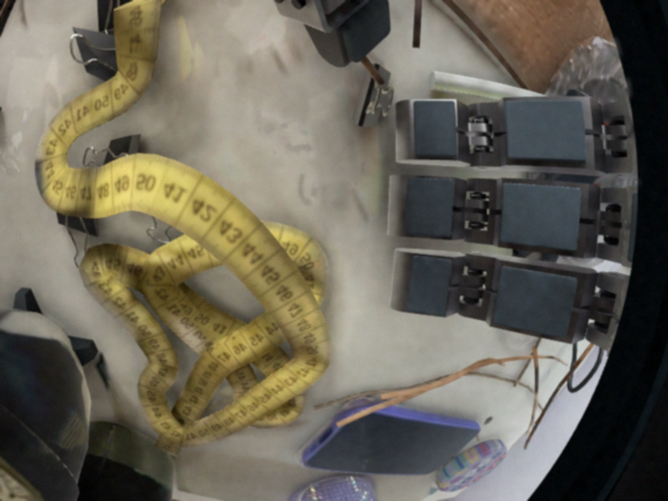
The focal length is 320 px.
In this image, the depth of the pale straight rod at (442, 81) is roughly 119 millimetres.
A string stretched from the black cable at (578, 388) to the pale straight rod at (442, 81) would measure 249 millimetres.
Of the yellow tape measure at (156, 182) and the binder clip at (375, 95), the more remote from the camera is the binder clip.
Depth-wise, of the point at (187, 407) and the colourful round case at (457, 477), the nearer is the point at (187, 407).
